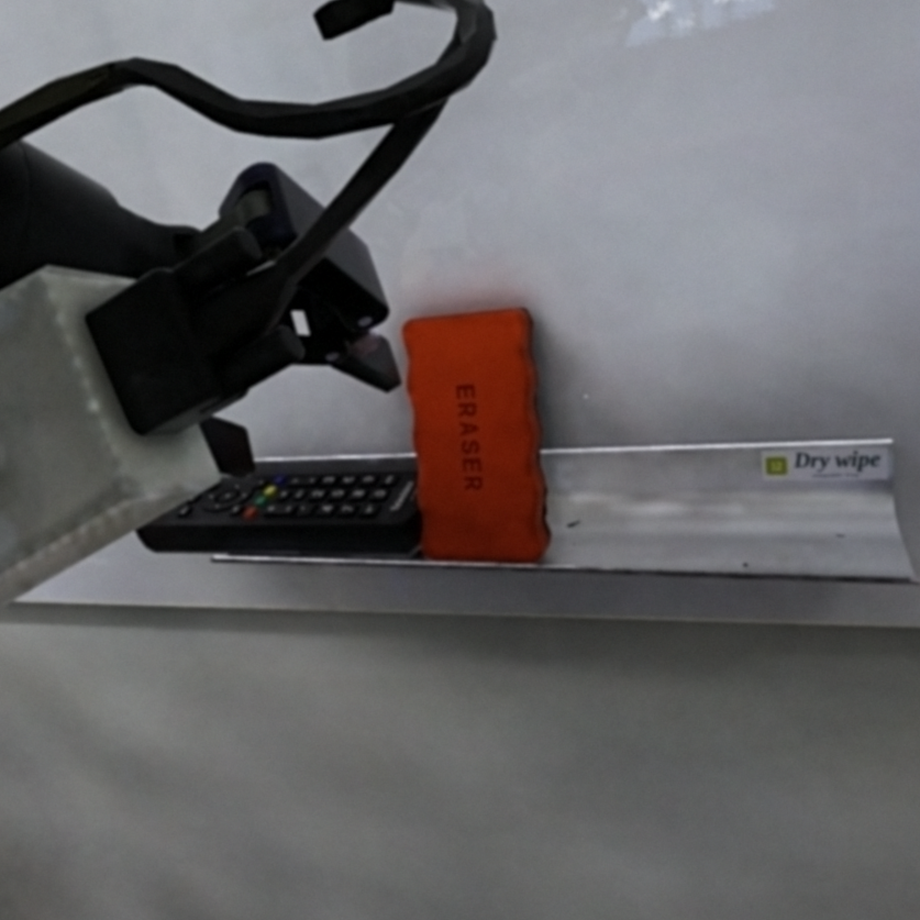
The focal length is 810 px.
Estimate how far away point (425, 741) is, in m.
0.537
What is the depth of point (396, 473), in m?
0.417
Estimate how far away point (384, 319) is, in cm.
25.3
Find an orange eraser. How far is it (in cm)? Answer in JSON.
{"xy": [473, 502], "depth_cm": 35.8}
